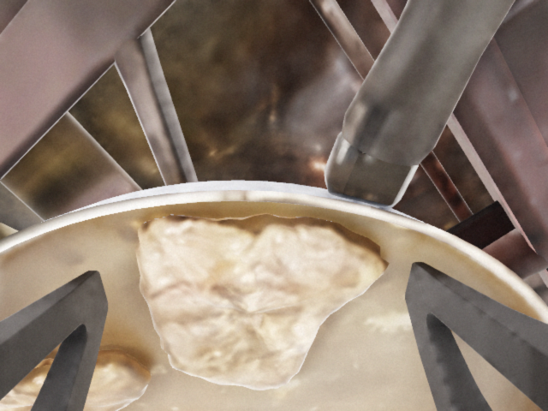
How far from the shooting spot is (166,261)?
113 millimetres

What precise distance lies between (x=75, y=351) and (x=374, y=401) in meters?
0.123

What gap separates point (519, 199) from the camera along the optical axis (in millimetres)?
121

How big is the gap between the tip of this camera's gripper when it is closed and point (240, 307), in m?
0.013

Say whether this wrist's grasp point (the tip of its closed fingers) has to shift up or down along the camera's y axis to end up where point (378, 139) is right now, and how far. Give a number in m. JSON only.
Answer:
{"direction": "up", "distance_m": 0.036}

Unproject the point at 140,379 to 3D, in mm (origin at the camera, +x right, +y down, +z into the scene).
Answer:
(-48, 63, 144)

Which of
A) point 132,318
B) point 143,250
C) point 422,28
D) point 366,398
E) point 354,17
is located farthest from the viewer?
point 354,17

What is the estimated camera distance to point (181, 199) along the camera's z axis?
82 millimetres

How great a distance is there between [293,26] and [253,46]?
2.2 centimetres

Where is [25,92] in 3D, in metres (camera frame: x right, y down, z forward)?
(-0.062, -0.028, 0.099)

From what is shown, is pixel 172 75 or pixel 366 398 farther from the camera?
pixel 172 75

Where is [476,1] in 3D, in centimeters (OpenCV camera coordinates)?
(3.2, -3.3, 6.4)

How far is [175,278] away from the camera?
0.116 meters

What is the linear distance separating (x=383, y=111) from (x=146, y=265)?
0.078 meters

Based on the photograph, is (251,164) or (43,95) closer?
(43,95)

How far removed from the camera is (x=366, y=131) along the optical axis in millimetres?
79

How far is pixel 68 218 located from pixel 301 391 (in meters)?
0.121

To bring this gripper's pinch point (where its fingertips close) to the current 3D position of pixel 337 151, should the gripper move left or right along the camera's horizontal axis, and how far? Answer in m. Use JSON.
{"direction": "right", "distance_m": 0.018}

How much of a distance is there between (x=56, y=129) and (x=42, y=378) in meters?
0.091

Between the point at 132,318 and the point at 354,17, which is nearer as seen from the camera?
the point at 132,318

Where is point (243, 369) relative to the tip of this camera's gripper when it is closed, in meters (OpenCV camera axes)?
(-0.006, 0.035, 0.023)

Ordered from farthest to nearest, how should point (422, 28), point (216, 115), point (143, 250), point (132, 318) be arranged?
point (216, 115) → point (132, 318) → point (143, 250) → point (422, 28)

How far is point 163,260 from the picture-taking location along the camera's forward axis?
0.371 ft

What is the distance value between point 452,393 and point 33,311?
9.7cm

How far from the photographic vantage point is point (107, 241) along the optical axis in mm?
116

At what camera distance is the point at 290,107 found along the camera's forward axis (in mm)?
217

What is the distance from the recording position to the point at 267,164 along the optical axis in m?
0.234
